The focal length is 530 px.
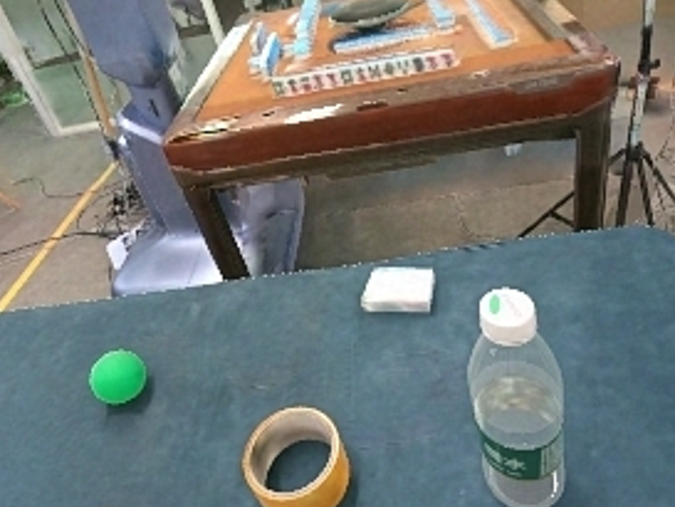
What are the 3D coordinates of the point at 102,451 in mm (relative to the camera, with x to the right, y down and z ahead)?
(-253, 214, 582)

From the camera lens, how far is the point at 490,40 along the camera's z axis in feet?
4.070

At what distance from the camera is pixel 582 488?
44.8cm

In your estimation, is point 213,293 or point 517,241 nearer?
point 517,241

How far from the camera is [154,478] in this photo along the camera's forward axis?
544 mm

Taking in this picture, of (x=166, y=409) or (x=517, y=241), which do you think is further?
(x=517, y=241)

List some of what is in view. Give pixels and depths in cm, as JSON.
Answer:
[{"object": "clear water bottle", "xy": [527, 406], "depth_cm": 34.3}, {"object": "green ball", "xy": [107, 377], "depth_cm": 59.2}, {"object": "small white box", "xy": [411, 295], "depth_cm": 63.0}]

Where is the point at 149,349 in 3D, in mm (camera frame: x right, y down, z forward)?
(-240, 123, 685)

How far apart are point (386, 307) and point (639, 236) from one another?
328 millimetres

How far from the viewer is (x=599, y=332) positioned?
55.8 cm

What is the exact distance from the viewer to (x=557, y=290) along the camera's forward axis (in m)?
0.613

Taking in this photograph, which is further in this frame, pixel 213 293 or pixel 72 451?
pixel 213 293

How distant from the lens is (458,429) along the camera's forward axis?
512 millimetres

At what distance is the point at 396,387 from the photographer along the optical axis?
562 millimetres

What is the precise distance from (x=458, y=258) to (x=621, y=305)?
19.7 centimetres

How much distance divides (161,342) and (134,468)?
172mm

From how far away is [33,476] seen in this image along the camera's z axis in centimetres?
57.8

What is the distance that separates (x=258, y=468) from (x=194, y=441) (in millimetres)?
102
